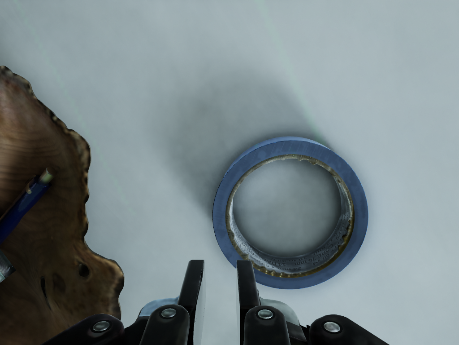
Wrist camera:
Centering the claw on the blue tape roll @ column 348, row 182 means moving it 7.4 centimetres right and 3.1 centimetres up.
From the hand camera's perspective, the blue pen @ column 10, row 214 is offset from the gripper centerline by 0.8 centimetres up.
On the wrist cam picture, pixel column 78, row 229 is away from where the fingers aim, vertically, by 0.8 centimetres up.
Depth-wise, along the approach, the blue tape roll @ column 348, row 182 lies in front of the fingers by 5.9 centimetres.
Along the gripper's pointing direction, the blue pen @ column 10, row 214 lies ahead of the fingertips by 6.9 centimetres.
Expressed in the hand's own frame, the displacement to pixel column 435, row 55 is 13.0 centimetres right, 10.6 centimetres up and 8.0 centimetres forward.
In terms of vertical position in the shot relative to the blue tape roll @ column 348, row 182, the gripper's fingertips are further down.
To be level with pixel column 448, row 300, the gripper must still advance 7.7 centimetres.
